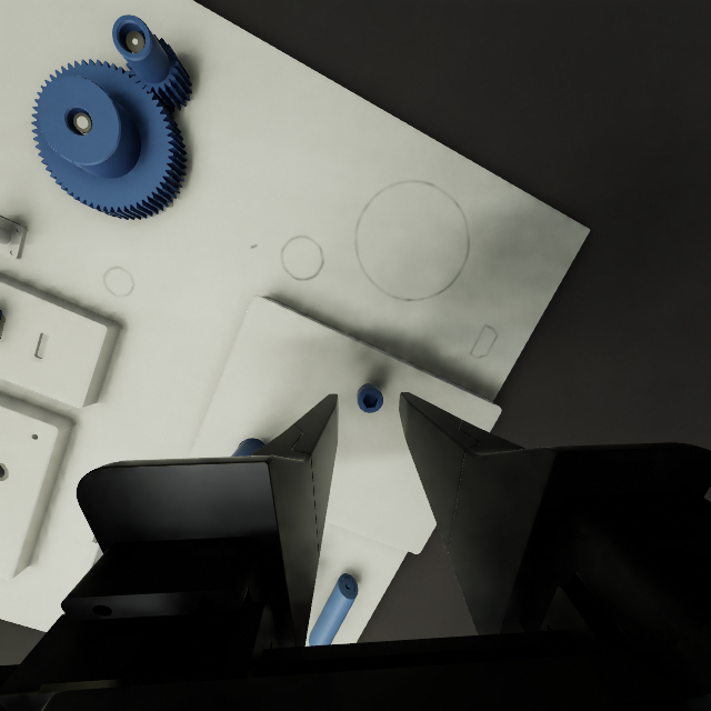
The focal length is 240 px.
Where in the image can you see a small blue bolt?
(369, 399)

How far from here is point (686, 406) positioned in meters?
0.161

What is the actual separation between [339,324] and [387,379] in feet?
0.136

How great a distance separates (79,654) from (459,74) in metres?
0.228

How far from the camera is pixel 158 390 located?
14.0cm

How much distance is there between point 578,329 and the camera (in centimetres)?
15.0

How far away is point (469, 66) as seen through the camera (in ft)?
0.411

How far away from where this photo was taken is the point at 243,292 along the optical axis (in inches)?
5.23

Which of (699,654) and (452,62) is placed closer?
(699,654)

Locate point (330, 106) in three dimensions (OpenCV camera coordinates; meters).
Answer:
(-0.013, -0.126, 0.120)

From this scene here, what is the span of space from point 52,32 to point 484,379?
279 mm

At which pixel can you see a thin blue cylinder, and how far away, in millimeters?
[350,590], 155 millimeters

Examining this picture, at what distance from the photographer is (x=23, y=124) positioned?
0.117 metres

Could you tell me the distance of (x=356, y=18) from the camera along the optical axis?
0.394ft

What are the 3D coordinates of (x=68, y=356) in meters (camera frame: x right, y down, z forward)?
(-0.152, 0.000, 0.126)

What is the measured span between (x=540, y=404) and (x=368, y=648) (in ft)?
0.564

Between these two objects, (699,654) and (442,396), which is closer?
(699,654)

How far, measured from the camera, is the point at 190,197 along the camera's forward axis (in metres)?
0.124
